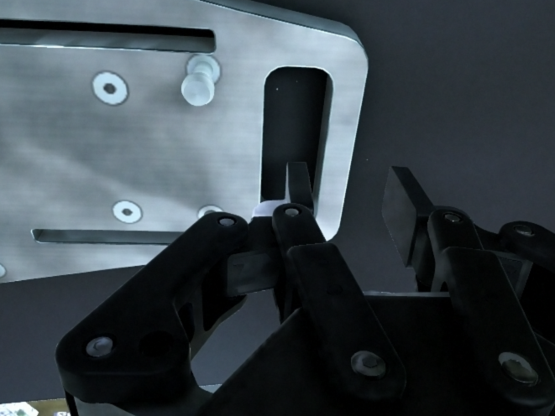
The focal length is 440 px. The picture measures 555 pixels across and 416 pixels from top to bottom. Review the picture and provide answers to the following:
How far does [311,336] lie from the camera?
87mm

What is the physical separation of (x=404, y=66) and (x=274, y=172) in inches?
3.38

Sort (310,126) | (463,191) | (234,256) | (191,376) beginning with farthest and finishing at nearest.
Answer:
(463,191) > (310,126) > (234,256) > (191,376)

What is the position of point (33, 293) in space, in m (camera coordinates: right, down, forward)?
(-0.164, 0.058, 0.297)

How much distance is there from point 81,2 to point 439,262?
0.158m

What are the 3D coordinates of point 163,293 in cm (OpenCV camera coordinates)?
(-2.4, 1.8, 9.3)

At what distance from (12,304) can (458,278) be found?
0.307 metres

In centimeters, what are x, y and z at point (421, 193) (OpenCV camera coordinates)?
(4.8, -0.5, 14.5)

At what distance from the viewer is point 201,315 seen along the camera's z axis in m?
0.109

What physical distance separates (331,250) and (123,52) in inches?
5.12

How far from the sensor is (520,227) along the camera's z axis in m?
0.121

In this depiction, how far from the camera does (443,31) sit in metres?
0.198

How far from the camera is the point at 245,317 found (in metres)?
0.318

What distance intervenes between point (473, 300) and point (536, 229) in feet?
0.159

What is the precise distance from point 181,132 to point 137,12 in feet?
0.176

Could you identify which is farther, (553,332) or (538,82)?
(538,82)

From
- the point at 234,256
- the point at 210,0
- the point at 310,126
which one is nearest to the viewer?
the point at 234,256

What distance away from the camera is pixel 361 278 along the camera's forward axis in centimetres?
29.7

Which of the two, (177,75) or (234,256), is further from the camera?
(177,75)

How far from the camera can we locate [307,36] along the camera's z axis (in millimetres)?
176

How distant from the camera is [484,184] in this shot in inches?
9.89

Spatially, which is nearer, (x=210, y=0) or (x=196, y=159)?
(x=210, y=0)

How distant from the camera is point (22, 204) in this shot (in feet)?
0.735
